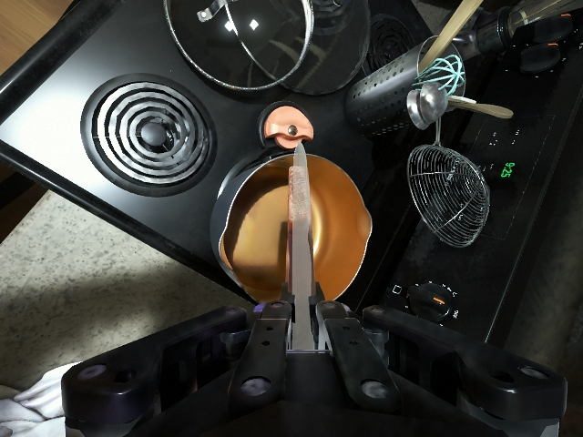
What distance is the spot at pixel [366, 365] from the camera at (m)?
Answer:
approximately 0.067 m
What distance is the stove knob seen at [556, 33] from the camera at (m)?
Answer:
approximately 0.482 m
What distance is the spot at pixel [389, 32] from the camera at (m)?
Answer:
approximately 0.602 m
What distance is the teal whisk seen at [455, 79] from the camera at (m)?
Answer:
approximately 0.365 m
What distance is the steel skimmer seen at [437, 139] from the camera at (m)?
Answer:
approximately 0.414 m
